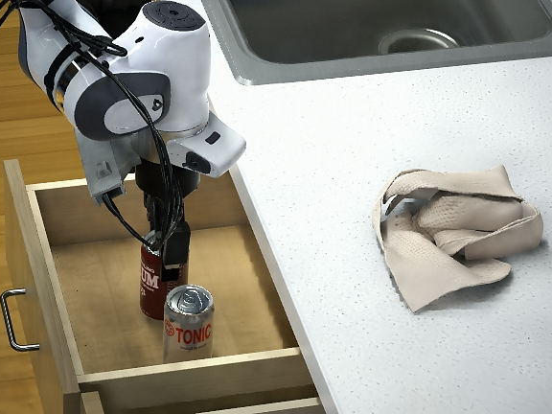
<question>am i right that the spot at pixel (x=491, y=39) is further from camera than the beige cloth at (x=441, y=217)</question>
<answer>yes</answer>
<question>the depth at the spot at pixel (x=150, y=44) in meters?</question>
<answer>2.27</answer>
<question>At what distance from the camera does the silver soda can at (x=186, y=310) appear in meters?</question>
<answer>2.40</answer>
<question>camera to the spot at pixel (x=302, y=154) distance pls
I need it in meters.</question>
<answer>2.56</answer>
